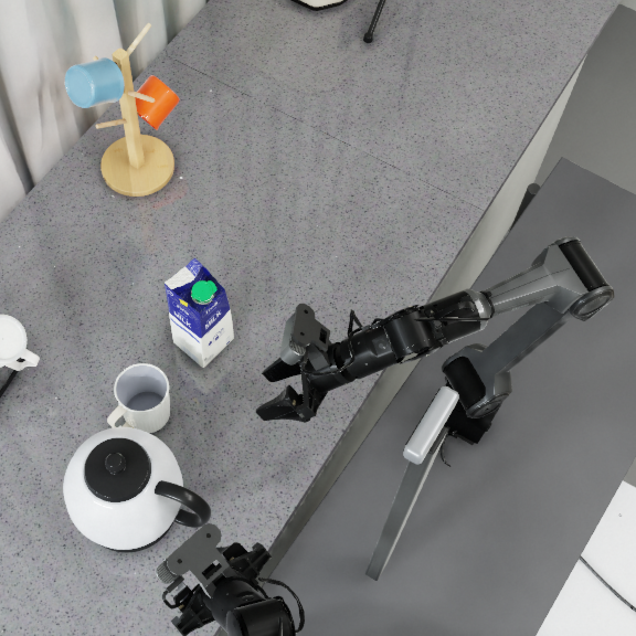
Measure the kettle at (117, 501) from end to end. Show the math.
True size ≈ 16.7 cm
Edge pixels: (78, 529), (176, 460)
Apparent size = √((176 - 78)² + (529 - 460)²) = 120 px
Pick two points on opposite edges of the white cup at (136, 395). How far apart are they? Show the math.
True size ≈ 8.6 cm
Edge pixels: (113, 392), (169, 401)
Apparent size = √((169 - 113)² + (401 - 392)²) = 57 px
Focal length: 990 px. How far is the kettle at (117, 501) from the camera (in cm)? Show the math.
Depth = focal length × true size / apparent size = 990 × 16.7 / 120 = 137.8 cm
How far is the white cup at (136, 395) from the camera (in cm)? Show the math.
Depth = focal length × true size / apparent size = 990 × 8.6 / 57 = 149.4 cm
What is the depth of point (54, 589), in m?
1.455
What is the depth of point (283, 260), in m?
1.724
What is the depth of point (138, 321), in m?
1.668
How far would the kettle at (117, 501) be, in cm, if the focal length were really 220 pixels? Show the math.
Depth = focal length × true size / apparent size = 220 × 16.7 / 120 = 30.6 cm
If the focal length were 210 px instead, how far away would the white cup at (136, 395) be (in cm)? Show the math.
Depth = focal length × true size / apparent size = 210 × 8.6 / 57 = 31.7 cm
